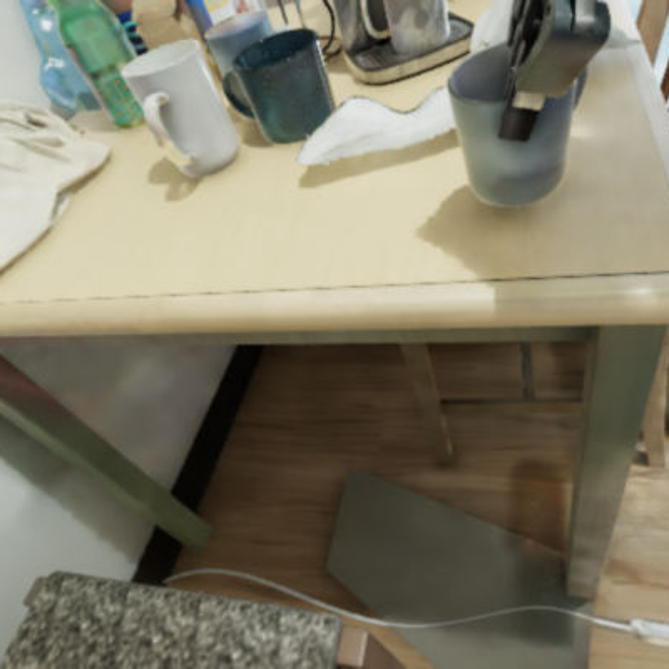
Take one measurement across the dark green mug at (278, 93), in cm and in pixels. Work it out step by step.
Physical span ~ 13.4 cm
Endpoints: (264, 38), (292, 143)
Span in pixels = sqrt((292 - 264)**2 + (143 - 38)**2) = 109 px
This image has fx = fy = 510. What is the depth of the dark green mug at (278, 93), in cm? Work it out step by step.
Distance = focal length * physical span / span in pixels = 510 * 13.4 / 109 = 62.7 cm
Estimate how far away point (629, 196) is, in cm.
40.7
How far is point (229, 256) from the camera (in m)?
0.488
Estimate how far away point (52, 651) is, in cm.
58.0
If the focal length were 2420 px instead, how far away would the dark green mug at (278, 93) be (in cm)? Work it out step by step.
Distance = focal length * physical span / span in pixels = 2420 * 13.4 / 109 = 297.5 cm
